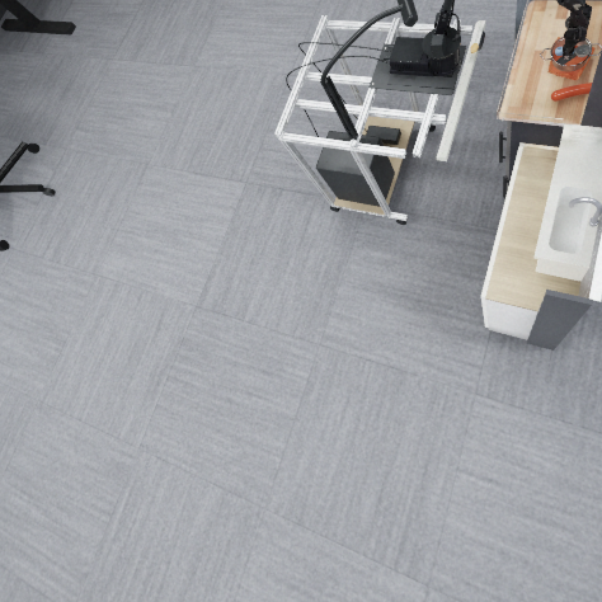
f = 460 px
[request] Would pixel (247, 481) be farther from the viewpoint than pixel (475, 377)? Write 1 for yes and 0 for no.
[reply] 1
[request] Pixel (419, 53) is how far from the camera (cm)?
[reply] 121 centimeters.
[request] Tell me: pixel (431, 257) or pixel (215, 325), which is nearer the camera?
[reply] Pixel (431, 257).
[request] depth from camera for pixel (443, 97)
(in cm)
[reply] 187 centimeters.
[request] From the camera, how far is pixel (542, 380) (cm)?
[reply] 149 centimeters.
